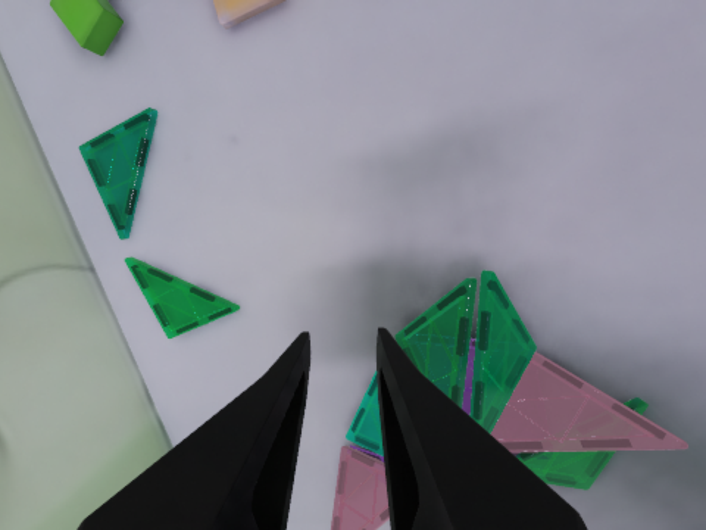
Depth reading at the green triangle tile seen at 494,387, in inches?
About 5.7 inches from the camera.
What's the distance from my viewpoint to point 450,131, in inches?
Looks like 6.1 inches.
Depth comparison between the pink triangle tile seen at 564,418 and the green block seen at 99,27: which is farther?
The green block, by depth.
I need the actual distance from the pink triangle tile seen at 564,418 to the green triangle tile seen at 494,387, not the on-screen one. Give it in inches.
1.5 inches
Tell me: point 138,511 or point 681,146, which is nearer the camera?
Point 138,511 is closest.
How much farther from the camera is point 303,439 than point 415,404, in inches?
It's 6.5 inches deeper.
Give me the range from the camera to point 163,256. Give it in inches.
Point 163,256 sits about 8.5 inches away.
